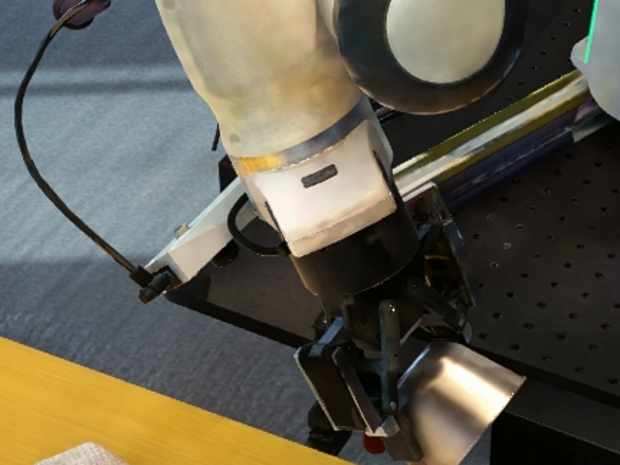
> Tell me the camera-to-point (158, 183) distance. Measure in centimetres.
274 cm.
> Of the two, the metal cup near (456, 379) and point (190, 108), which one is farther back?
Point (190, 108).
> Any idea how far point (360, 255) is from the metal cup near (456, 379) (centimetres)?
11 cm.
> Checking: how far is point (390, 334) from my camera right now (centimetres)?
112 cm.
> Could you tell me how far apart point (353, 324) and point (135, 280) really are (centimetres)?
13 cm.
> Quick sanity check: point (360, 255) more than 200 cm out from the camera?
Nope.
